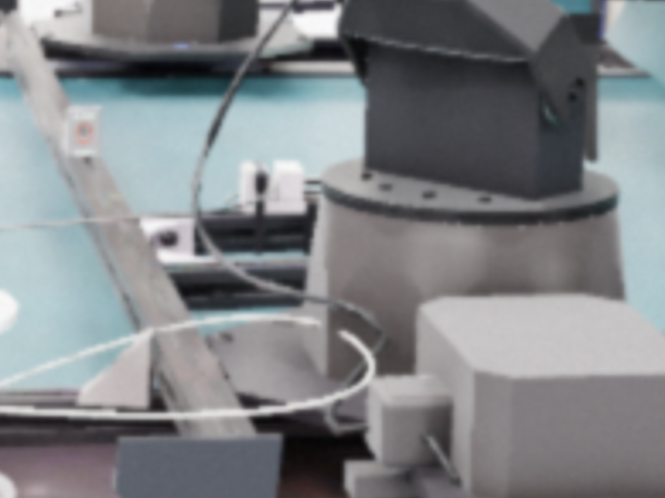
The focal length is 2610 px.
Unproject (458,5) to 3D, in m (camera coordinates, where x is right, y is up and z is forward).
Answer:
(0.048, 0.094, 1.002)

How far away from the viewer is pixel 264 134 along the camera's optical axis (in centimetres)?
178.5

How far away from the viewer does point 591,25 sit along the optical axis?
1138 mm

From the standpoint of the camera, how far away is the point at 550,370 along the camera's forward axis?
90.1 centimetres

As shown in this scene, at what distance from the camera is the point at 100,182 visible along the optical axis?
4.719ft

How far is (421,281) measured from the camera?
3.336 ft

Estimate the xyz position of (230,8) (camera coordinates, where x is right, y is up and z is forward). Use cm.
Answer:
(-7.5, 17.8, 193.2)

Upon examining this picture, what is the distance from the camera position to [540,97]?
3.353 feet

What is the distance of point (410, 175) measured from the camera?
1069 millimetres

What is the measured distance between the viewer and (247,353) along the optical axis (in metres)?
1.083

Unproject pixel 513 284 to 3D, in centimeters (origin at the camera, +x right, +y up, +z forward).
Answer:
(7.0, -1.4, 101.7)

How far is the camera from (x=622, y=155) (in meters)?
1.757
